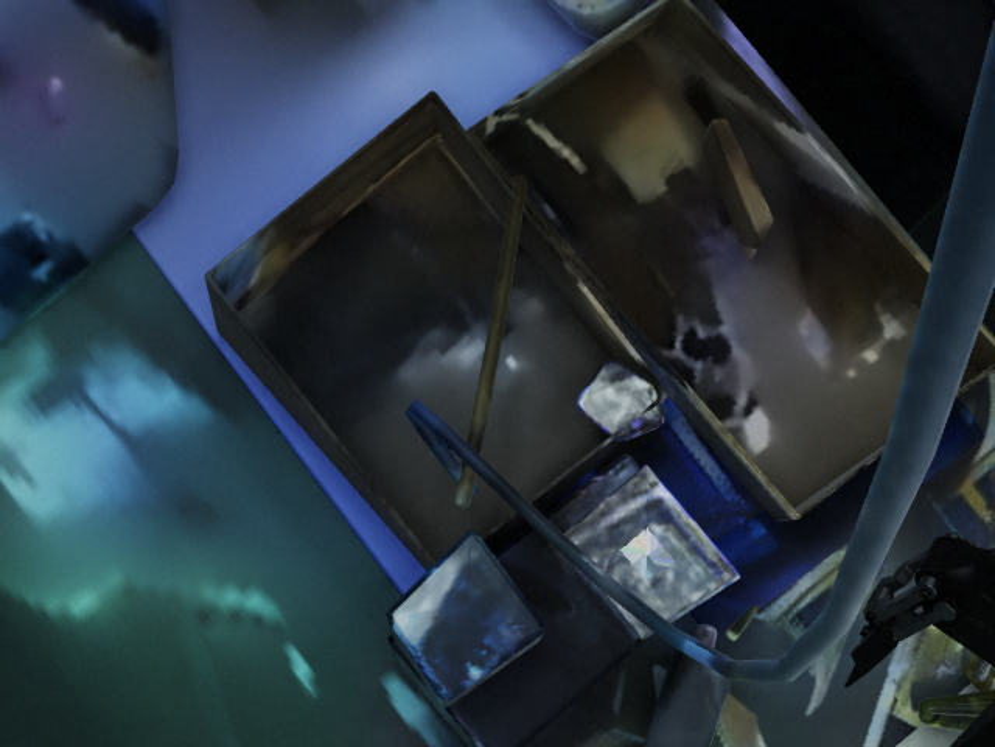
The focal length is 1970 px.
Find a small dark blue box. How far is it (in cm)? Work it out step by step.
Position in the image: (474, 641)
Endpoints: (407, 657), (511, 580)
Size in the image = √((511 - 407)² + (657 - 580)²) = 129 px
Physical size ≈ 6.6 cm
Depth = focal length · physical size / size in the image = 1970 · 6.6 / 129 = 100.8 cm
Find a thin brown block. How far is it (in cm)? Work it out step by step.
Position in the image: (728, 181)
Endpoints: (712, 120), (761, 242)
Size in the image = √((761 - 712)² + (242 - 120)²) = 131 px
Physical size ≈ 8.0 cm
Depth = focal length · physical size / size in the image = 1970 · 8.0 / 131 = 120.3 cm
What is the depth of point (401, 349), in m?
1.180
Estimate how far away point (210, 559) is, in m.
1.155
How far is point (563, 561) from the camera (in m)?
1.060
